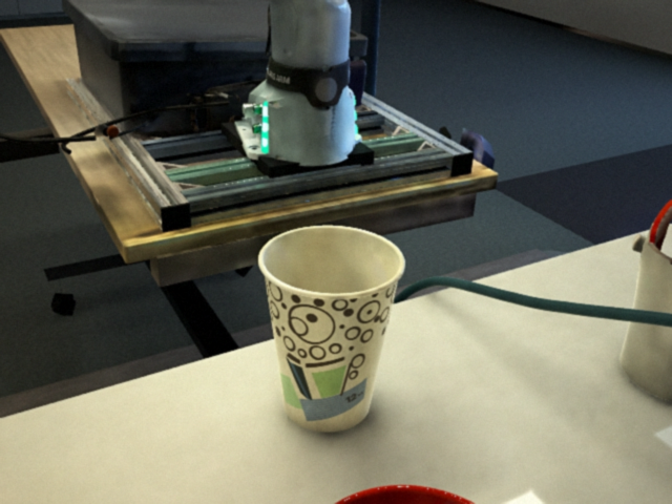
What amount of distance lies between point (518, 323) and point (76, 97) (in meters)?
1.056

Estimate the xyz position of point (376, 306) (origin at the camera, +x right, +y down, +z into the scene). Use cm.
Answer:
(2.4, 3.2, 43.4)

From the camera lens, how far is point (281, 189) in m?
1.046

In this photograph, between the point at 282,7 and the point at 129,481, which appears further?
the point at 282,7

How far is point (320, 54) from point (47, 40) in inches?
41.43

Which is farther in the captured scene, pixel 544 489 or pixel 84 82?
pixel 84 82

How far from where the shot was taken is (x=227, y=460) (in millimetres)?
458

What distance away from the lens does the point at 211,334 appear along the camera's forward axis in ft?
5.874

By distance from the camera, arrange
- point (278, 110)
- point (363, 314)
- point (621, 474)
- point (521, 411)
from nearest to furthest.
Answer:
point (363, 314) < point (621, 474) < point (521, 411) < point (278, 110)

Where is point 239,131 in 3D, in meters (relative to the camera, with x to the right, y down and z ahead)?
(-0.151, -0.188, 1.161)

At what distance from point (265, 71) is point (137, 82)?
0.716ft

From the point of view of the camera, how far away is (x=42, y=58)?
165.4 centimetres

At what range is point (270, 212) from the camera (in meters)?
1.044

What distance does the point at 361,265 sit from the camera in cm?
49.4

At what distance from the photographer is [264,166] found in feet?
3.514

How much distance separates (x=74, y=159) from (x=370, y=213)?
1.577 feet

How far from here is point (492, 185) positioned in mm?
1212

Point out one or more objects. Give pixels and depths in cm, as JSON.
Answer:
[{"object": "patterned paper cup", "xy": [333, 339], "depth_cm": 43.6}, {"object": "blue cable", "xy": [437, 280], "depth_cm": 61.7}]
